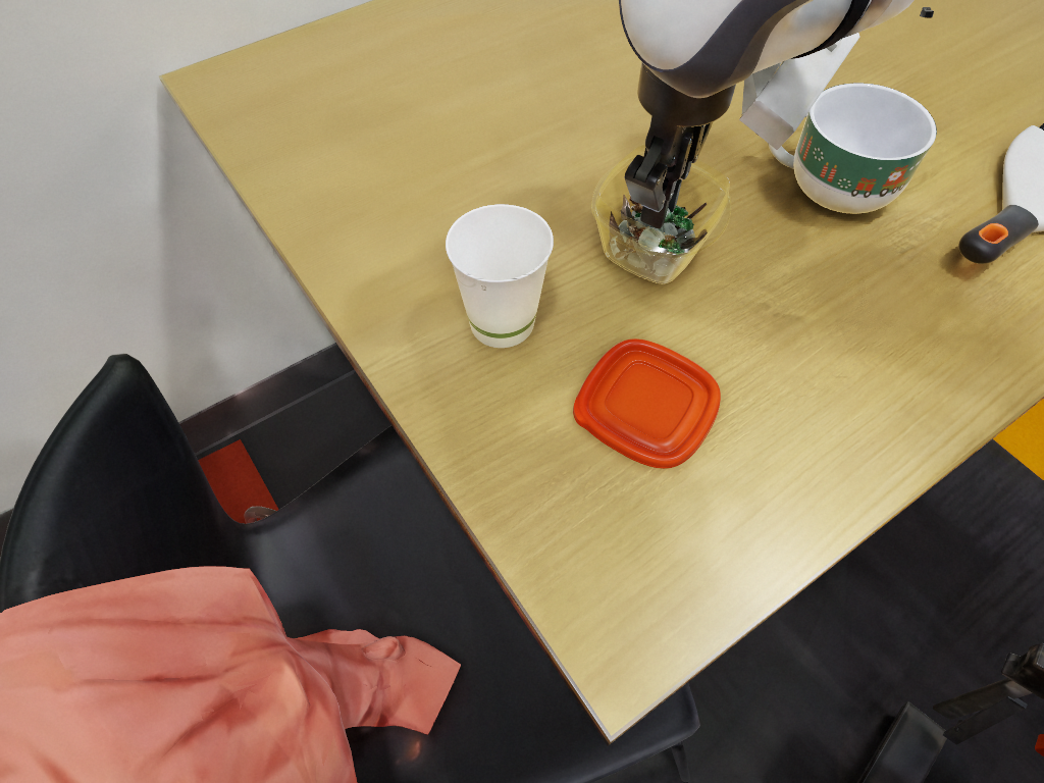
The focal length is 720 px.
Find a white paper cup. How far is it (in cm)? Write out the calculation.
Position in the image: (503, 249)
Edge pixels: (476, 338), (508, 204)
Size in pixels = √((508 - 476)² + (338 - 204)²) = 138 px
Actual size ≈ 12.3 cm
Depth = focal length · actual size / size in pixels = 720 · 12.3 / 138 = 64.2 cm
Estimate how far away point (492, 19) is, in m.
0.953
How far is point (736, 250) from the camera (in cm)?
72.9
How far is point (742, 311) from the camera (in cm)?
68.7
